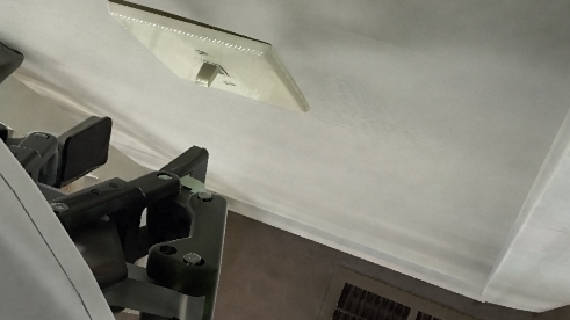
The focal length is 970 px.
The Euclidean distance from pixel [527, 152] to the light switch at [250, 75] measures 13.3 centimeters.
The z-distance from the camera to pixel [258, 264] is 166.1 centimeters.
Looking through the camera, the light switch at [250, 75] is about 46.7 centimeters away.
Pixel [304, 223] sits 159.3 centimeters from the camera.
Pixel [211, 110] appears at a camera distance of 67.8 centimeters.
Checking pixel [462, 45] against pixel [527, 152], the farther from the camera turns out to be pixel [527, 152].
The real-world distance between pixel [258, 264] and pixel [254, 106] is approximately 109.3 centimeters.
Pixel [259, 160] appears at a camera distance of 89.0 centimeters.
